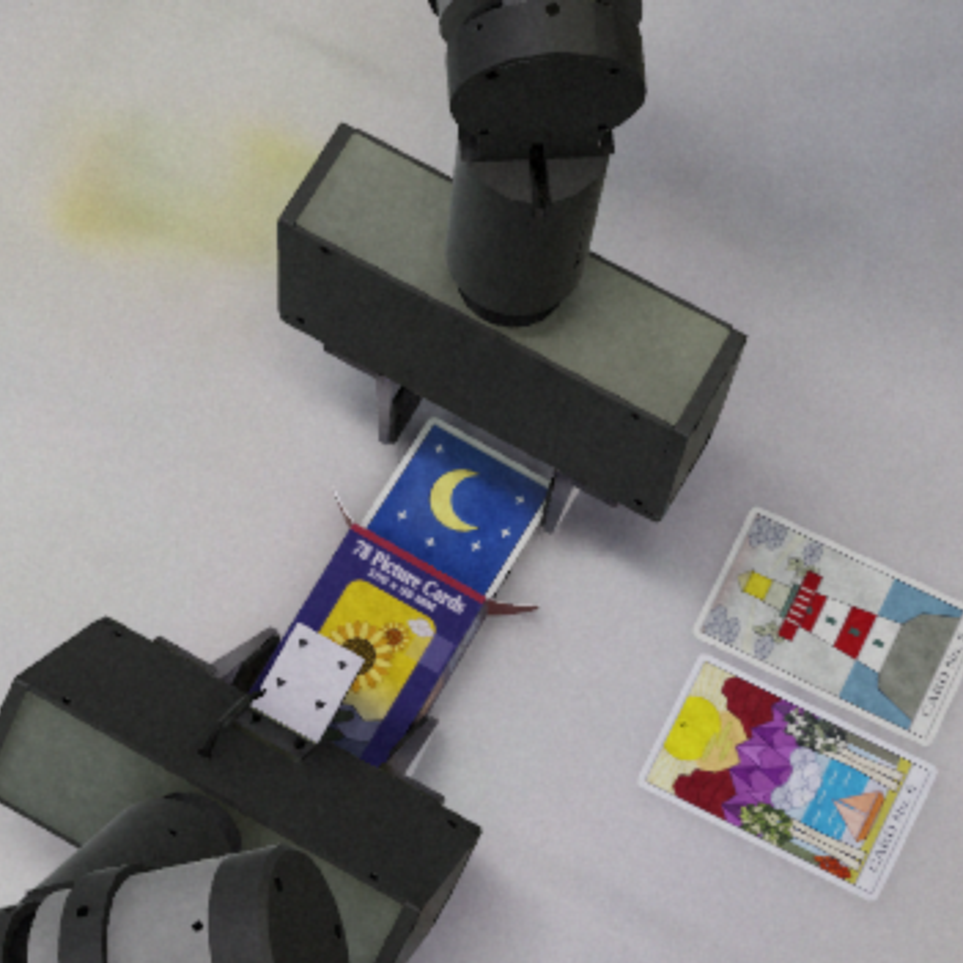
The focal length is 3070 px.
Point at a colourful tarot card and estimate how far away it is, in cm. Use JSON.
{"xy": [904, 640], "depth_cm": 118.9}
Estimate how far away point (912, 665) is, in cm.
118.6
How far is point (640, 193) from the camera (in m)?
1.242
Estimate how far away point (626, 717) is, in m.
1.185
